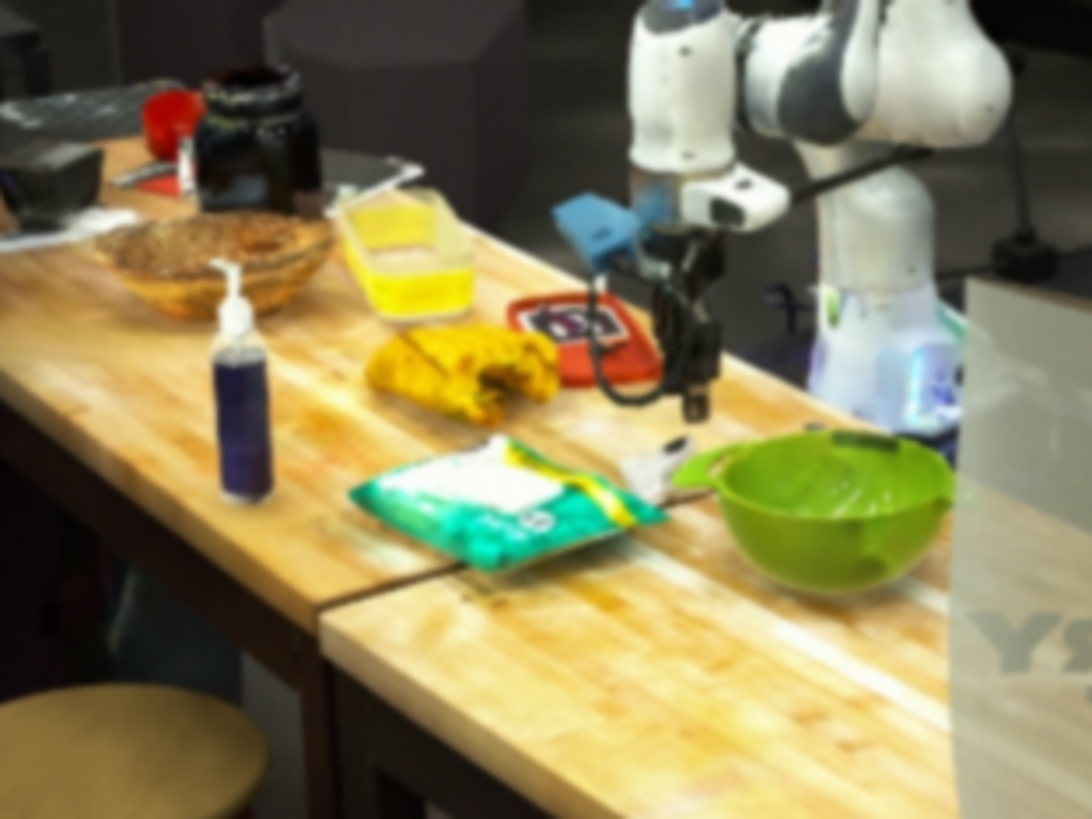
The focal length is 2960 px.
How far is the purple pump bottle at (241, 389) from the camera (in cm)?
260.5
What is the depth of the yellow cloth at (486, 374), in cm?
278.8
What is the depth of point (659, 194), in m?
2.450
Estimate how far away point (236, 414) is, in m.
2.529
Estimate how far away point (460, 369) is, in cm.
269.3
